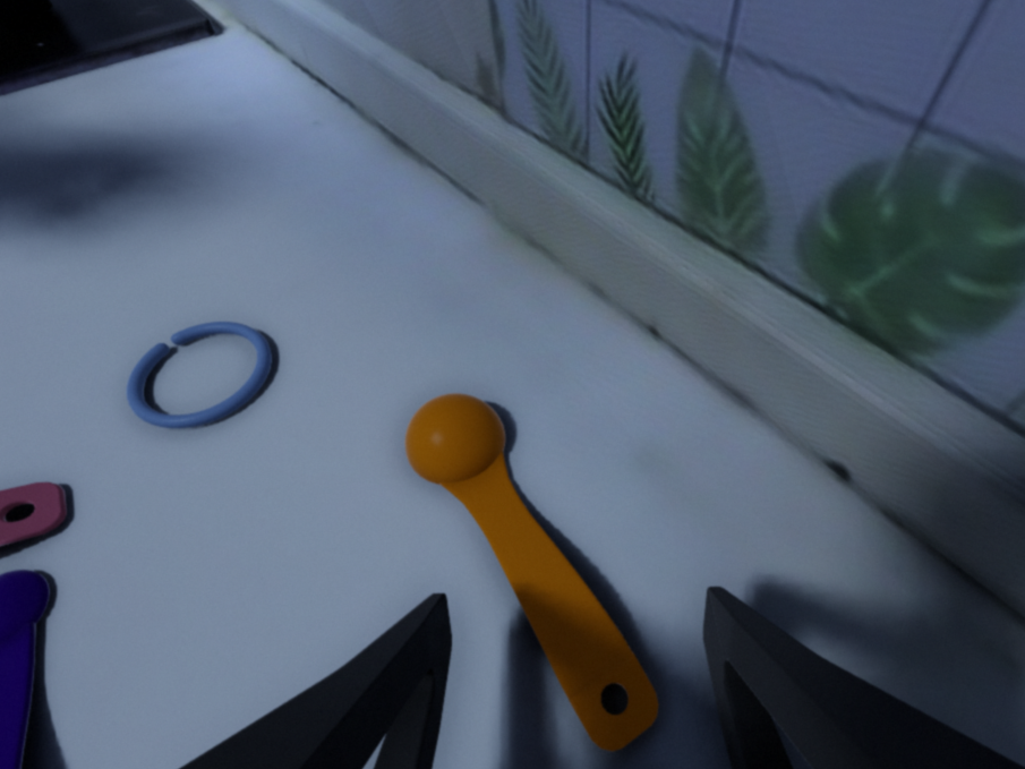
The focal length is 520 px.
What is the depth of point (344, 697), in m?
0.069
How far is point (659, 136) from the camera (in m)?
0.158
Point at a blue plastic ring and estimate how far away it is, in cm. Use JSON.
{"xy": [262, 350], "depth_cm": 18.0}
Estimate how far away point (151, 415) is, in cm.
16.5
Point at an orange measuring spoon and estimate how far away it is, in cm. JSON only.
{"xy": [470, 460], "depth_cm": 15.1}
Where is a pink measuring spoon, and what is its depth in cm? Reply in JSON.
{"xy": [44, 500], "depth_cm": 15.0}
